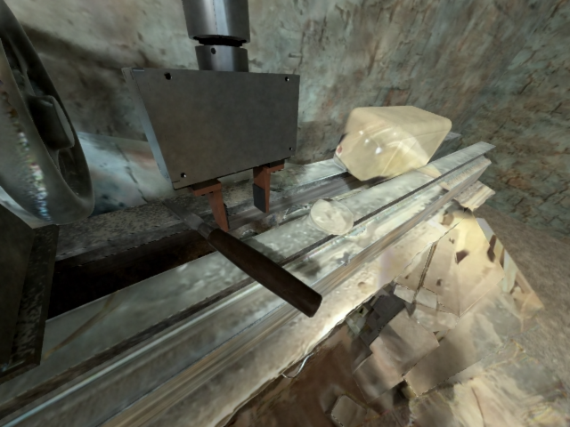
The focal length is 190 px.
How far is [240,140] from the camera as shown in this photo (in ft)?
0.600

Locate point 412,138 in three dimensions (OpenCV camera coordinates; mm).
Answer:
(283, -166, 425)

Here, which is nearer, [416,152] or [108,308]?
[108,308]

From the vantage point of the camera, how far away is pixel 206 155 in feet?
0.549

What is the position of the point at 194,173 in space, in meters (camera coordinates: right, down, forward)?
(-0.079, -0.035, 0.168)

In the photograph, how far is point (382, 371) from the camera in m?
0.625

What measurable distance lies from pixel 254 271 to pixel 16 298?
0.738 feet

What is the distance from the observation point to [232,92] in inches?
6.27

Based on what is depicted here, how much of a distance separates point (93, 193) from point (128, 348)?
178 millimetres

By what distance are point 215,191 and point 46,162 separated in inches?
4.32

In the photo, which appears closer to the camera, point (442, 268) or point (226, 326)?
point (226, 326)

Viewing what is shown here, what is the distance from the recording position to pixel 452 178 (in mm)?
709

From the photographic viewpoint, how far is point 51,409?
0.187m

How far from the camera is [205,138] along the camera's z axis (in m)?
0.161

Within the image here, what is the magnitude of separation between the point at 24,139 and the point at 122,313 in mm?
182

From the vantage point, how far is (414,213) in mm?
524
